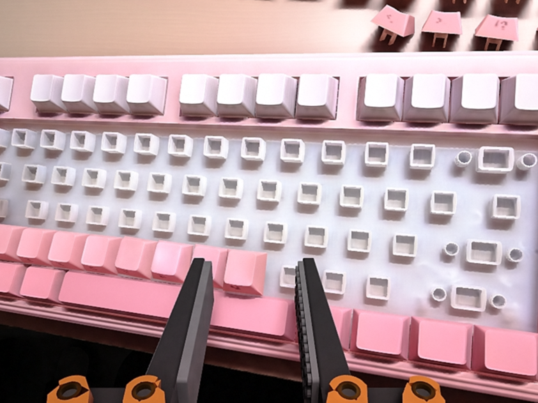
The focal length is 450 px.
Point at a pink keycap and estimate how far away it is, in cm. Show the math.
Location: (406, 22)
Edges: (385, 5), (400, 35)
Size in pixels = sqrt((400 - 385)**2 + (35 - 5)**2) = 34 px
True size ~ 1.7 cm
Depth = focal length * true size / size in pixels = 450 * 1.7 / 34 = 22.5 cm
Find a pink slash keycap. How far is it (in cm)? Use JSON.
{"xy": [496, 25], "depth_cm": 20.5}
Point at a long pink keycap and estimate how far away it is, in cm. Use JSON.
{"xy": [4, 240], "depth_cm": 23.2}
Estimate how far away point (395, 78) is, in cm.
18.8
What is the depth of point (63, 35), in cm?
28.8
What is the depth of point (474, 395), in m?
0.193
